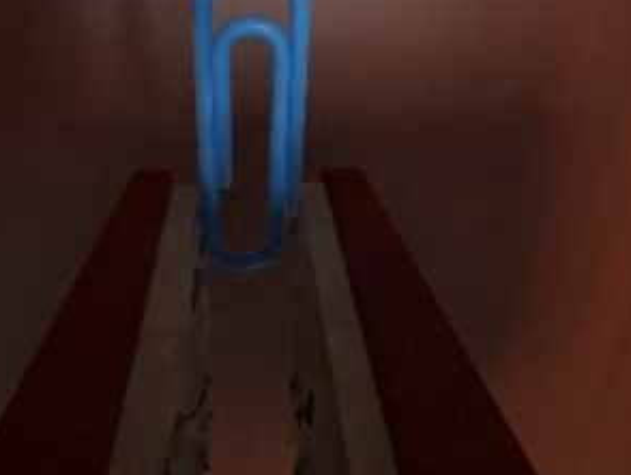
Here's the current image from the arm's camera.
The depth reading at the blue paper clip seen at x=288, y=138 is 0.058 metres.
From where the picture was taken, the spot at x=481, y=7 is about 0.099 metres away.
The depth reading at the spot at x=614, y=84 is 0.107 metres.
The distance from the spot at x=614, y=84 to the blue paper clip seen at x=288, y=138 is 0.066 metres.
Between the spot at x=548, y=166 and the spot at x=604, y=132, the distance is 0.009 metres.
